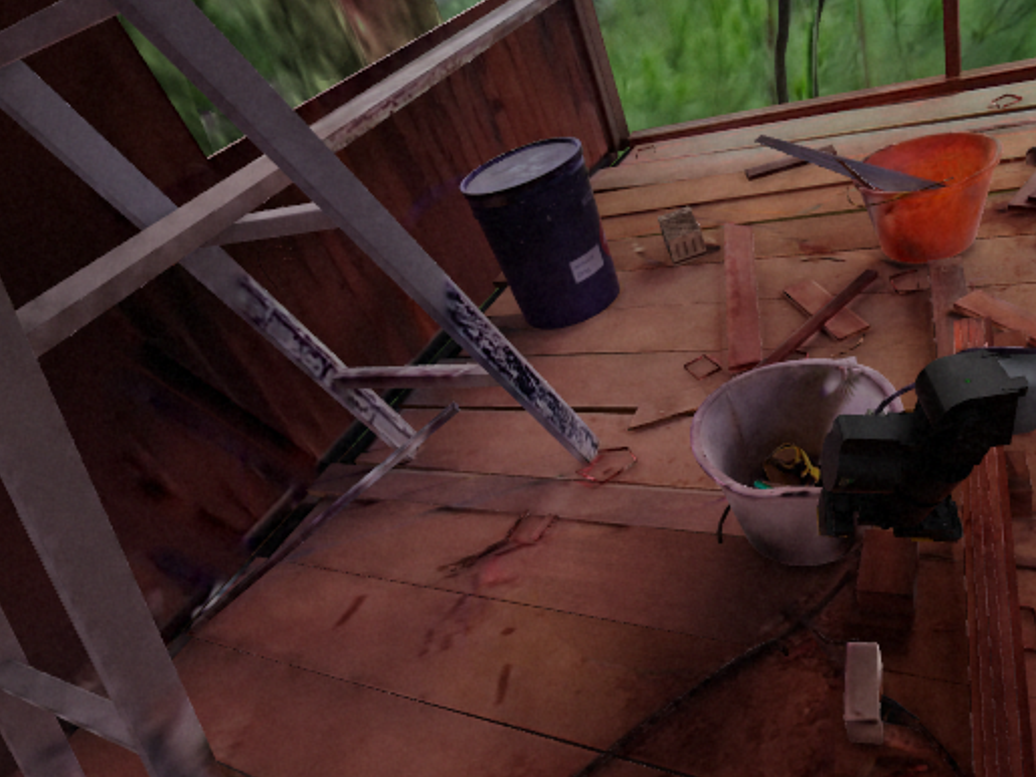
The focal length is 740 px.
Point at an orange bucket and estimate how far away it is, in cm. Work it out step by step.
Pixel: (900, 226)
Edge pixels: (897, 259), (937, 133)
Apparent size = √((937 − 897)² + (259 − 133)²) = 132 px
Actual size ≈ 29.9 cm
Distance from the camera = focal length × actual size ÷ apparent size = 740 × 29.9 ÷ 132 = 167.6 cm
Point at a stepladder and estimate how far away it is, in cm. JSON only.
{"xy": [23, 433], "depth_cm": 66.5}
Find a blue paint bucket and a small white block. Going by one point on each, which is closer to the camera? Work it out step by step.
Blue paint bucket: at (556, 230), depth ≈ 172.0 cm
Small white block: at (861, 699), depth ≈ 85.3 cm
Comparison: 85.3 < 172.0
Closer to the camera: small white block
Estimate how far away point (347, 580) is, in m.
1.384
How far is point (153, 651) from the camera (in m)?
0.781
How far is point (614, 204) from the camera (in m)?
2.432
